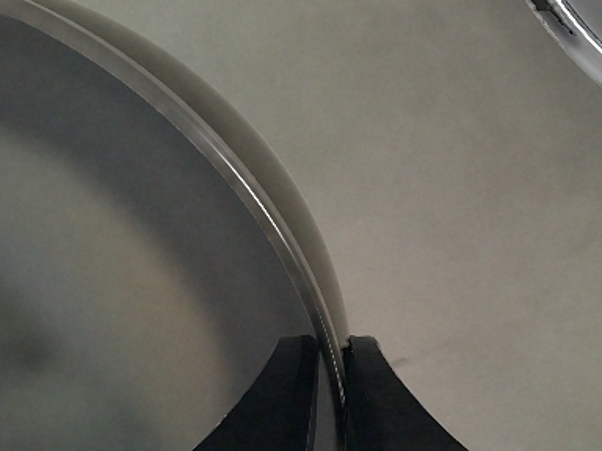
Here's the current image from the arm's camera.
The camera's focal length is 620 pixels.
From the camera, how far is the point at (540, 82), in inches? Around 8.1 in
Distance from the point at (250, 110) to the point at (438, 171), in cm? Around 7.4 cm
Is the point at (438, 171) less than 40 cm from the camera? Yep
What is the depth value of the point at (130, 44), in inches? Around 3.3 in
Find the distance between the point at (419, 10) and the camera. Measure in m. Around 0.206 m
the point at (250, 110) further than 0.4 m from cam Nope
